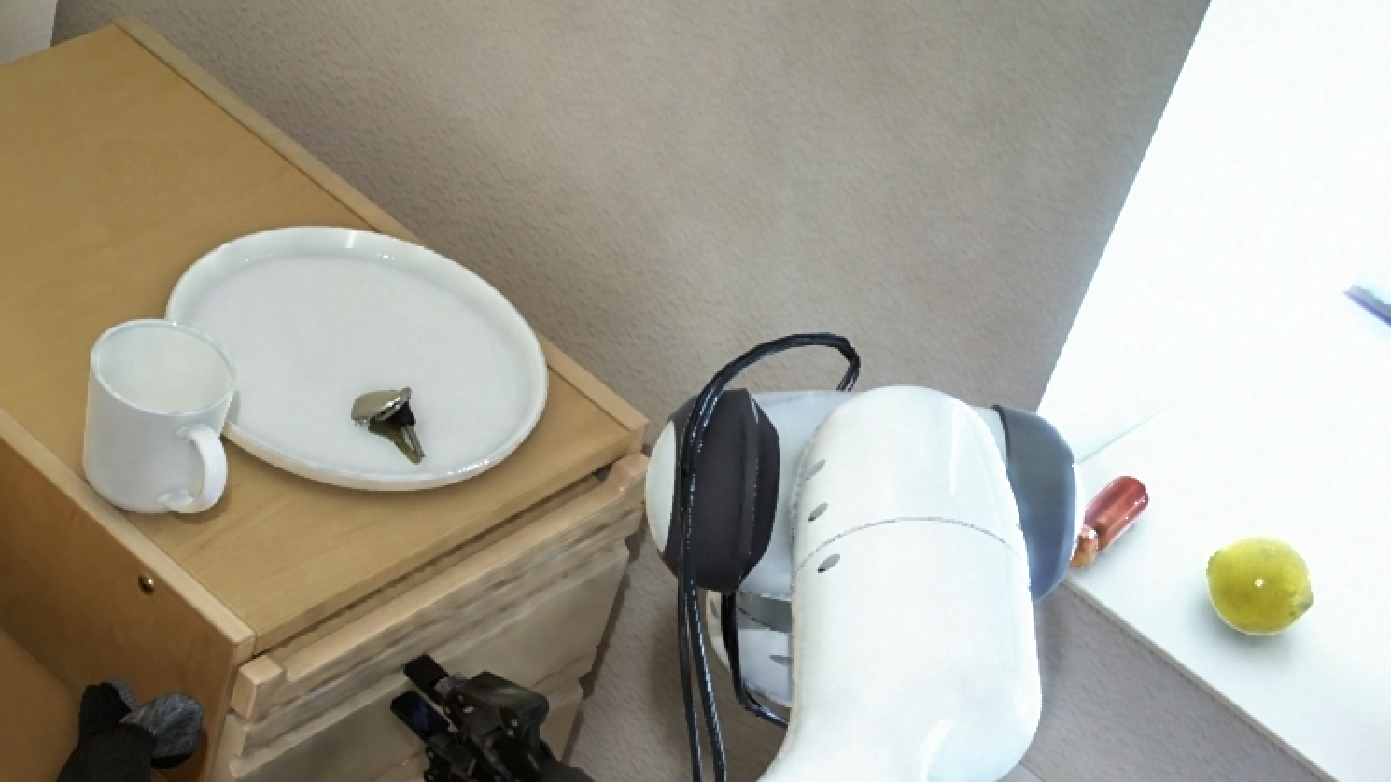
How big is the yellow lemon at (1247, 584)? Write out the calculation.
True size ≈ 6.8 cm
Edge pixels: (1208, 584), (1314, 584)
Size in pixels = 1314 - 1208 = 106 px
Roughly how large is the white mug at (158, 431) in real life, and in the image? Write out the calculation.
True size ≈ 12.3 cm
Edge pixels: (152, 512), (167, 321)
Size in pixels = √((167 - 152)² + (512 - 321)²) = 192 px
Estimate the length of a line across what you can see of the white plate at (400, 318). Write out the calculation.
True size ≈ 26.6 cm
Edge pixels: (166, 311), (544, 406)
Size in pixels = √((544 - 166)² + (406 - 311)²) = 390 px
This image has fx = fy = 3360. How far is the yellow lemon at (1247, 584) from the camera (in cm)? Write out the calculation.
Distance from the camera = focal length × true size / size in pixels = 3360 × 6.8 / 106 = 215.5 cm
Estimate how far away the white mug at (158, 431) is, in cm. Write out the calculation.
Distance from the camera = focal length × true size / size in pixels = 3360 × 12.3 / 192 = 215.2 cm
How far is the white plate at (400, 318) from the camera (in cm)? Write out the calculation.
Distance from the camera = focal length × true size / size in pixels = 3360 × 26.6 / 390 = 229.2 cm
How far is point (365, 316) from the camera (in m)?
2.335
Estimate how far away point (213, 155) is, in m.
2.447
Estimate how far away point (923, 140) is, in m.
2.188
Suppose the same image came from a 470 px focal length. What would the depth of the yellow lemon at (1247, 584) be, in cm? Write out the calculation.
Distance from the camera = focal length × true size / size in pixels = 470 × 6.8 / 106 = 30.2 cm
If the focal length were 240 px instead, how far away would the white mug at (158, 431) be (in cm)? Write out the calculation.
Distance from the camera = focal length × true size / size in pixels = 240 × 12.3 / 192 = 15.4 cm
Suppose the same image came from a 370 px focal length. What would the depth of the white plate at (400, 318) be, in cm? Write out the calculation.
Distance from the camera = focal length × true size / size in pixels = 370 × 26.6 / 390 = 25.2 cm
